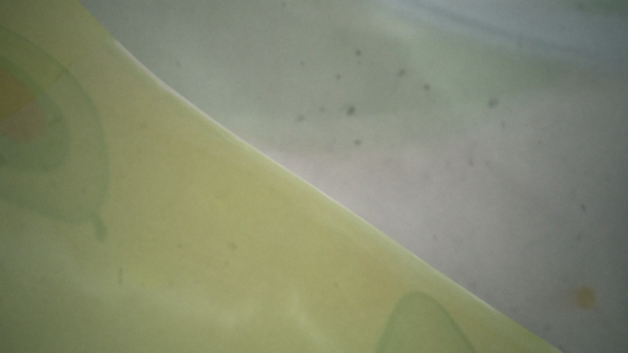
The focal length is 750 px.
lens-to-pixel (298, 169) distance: 21.8cm.
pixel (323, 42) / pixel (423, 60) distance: 3.0cm.
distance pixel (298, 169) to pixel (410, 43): 4.9cm.
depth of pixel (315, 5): 22.2cm.
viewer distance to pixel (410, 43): 22.0cm.
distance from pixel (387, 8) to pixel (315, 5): 2.1cm.
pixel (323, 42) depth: 22.1cm.
